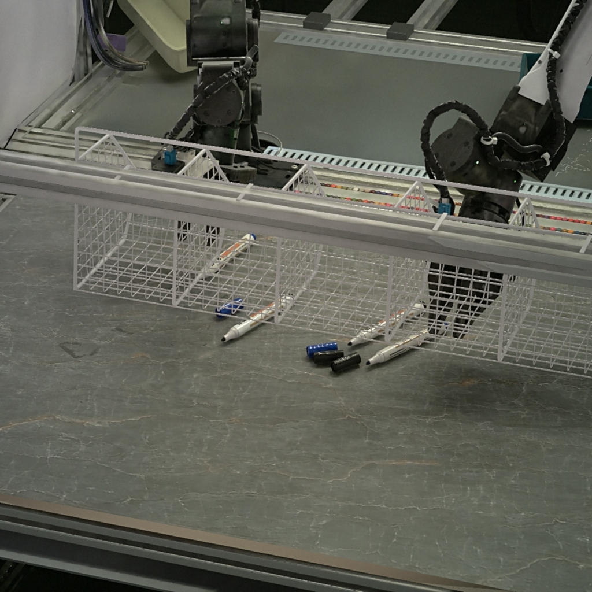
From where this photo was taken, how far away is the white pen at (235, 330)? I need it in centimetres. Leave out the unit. 273
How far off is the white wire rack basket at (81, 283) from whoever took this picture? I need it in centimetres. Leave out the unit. 233
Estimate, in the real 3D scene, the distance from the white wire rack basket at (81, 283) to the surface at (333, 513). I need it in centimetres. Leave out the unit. 36
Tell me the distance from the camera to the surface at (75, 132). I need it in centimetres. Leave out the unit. 225
